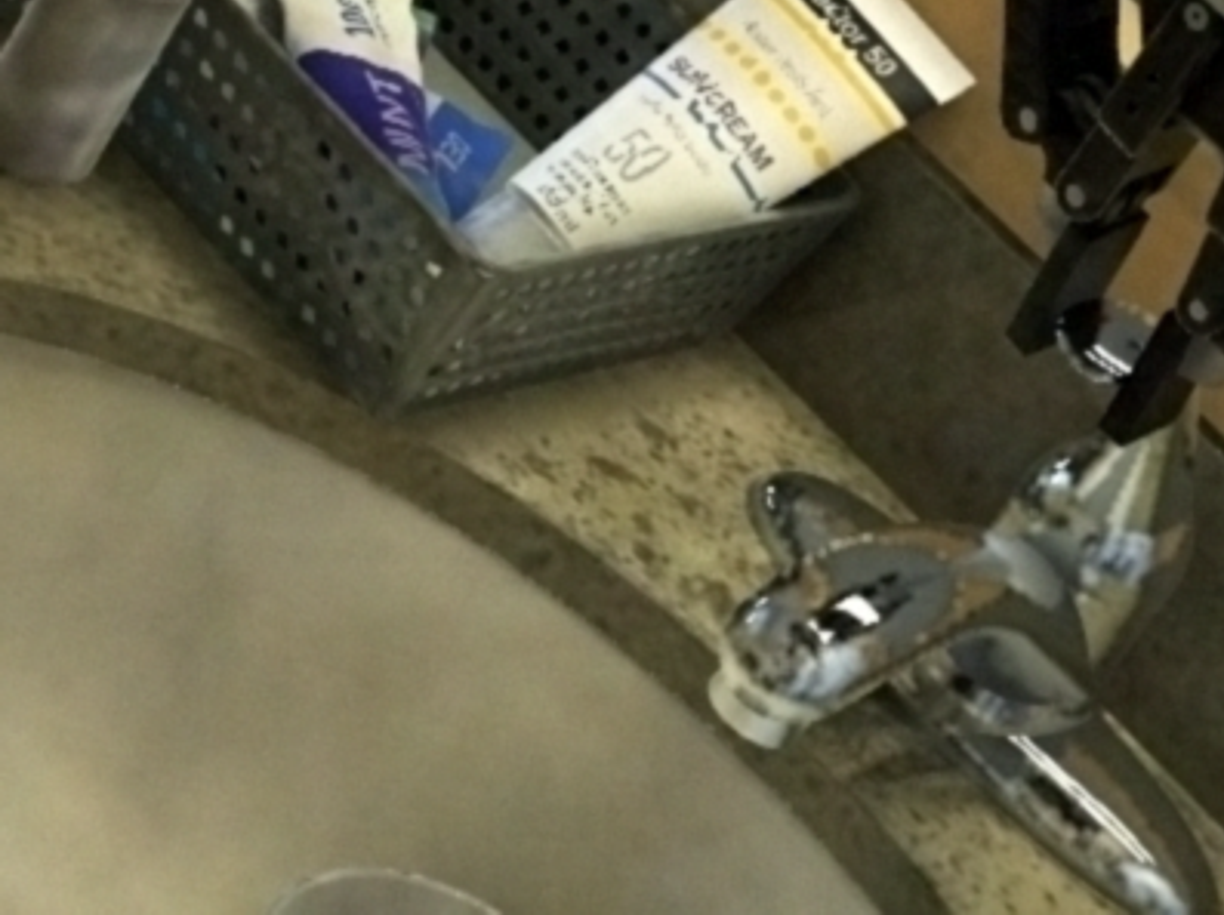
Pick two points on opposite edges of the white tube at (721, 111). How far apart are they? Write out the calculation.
True size ≈ 4.9 cm
Endpoints: (670, 49), (789, 193)
Size in the image = √((789 − 670)² + (193 − 49)²) = 187 px
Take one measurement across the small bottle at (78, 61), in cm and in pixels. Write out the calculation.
True size ≈ 3.2 cm
Endpoints: (16, 25), (135, 94)
Size in the image = √((135 − 16)² + (94 − 25)²) = 138 px
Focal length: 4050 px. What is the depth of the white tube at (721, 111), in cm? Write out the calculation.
Distance = focal length × true size / size in the image = 4050 × 4.9 / 187 = 106.1 cm
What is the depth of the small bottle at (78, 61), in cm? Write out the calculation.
Distance = focal length × true size / size in the image = 4050 × 3.2 / 138 = 93.9 cm
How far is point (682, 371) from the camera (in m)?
1.052
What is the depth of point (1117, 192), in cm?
85.2
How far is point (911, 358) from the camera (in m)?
1.051
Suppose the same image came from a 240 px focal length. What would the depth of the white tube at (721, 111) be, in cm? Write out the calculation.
Distance = focal length × true size / size in the image = 240 × 4.9 / 187 = 6.3 cm
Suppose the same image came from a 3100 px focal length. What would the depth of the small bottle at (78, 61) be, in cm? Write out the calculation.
Distance = focal length × true size / size in the image = 3100 × 3.2 / 138 = 71.9 cm
